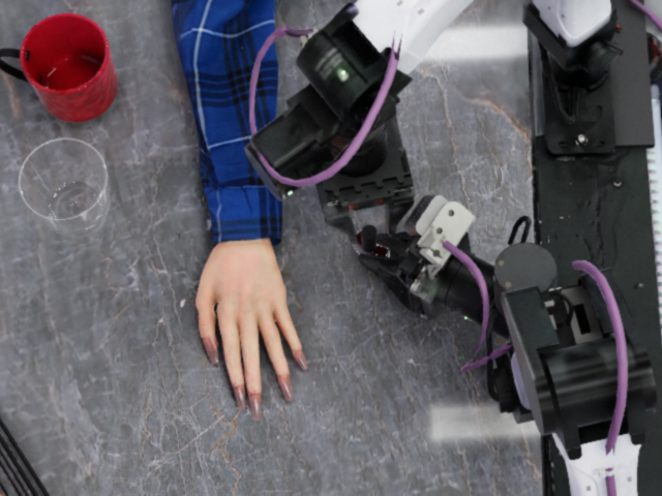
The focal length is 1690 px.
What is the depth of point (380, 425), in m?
1.64
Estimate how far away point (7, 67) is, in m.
1.74
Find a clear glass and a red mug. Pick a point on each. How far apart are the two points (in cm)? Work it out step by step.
Clear glass: at (66, 180), depth ≈ 172.2 cm
Red mug: at (80, 66), depth ≈ 177.4 cm
Offset across the image ≈ 12.1 cm
Depth offset = 177.4 - 172.2 = 5.2 cm
Total distance = sqrt(offset across the image^2 + depth offset^2) = sqrt(12.1^2 + 5.2^2) = 13.2 cm
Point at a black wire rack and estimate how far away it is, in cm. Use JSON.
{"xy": [29, 467], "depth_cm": 161.9}
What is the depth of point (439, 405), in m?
1.64
